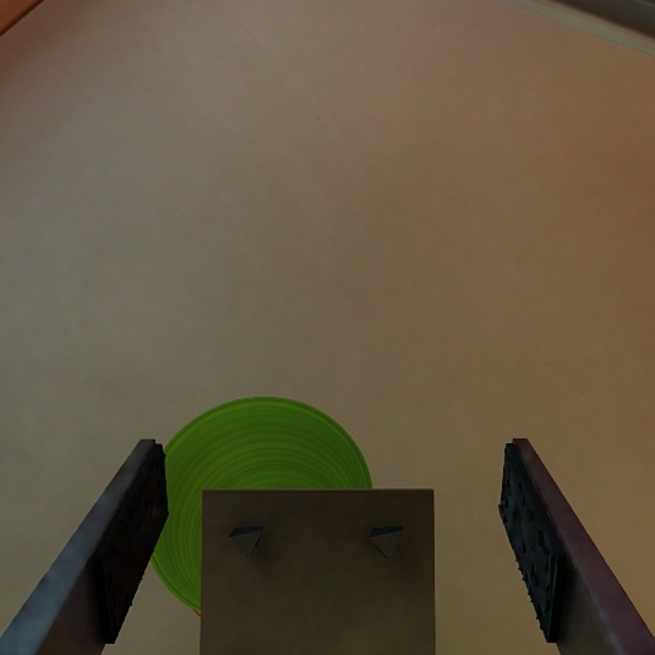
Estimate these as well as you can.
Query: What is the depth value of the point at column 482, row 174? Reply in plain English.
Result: In camera coordinates, the point at column 482, row 174 has a depth of 0.467 meters.
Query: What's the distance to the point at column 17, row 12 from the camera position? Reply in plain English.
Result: The scene depth at the point at column 17, row 12 is 0.555 meters.
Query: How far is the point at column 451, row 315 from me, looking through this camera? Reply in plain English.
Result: The estimated depth of the point at column 451, row 315 from the camera is 0.416 meters.
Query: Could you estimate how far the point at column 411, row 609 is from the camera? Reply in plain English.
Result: From the lens, the point at column 411, row 609 is about 0.084 meters away.
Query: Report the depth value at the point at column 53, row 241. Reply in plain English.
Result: The camera's distance to the point at column 53, row 241 comes out to 0.449 meters.
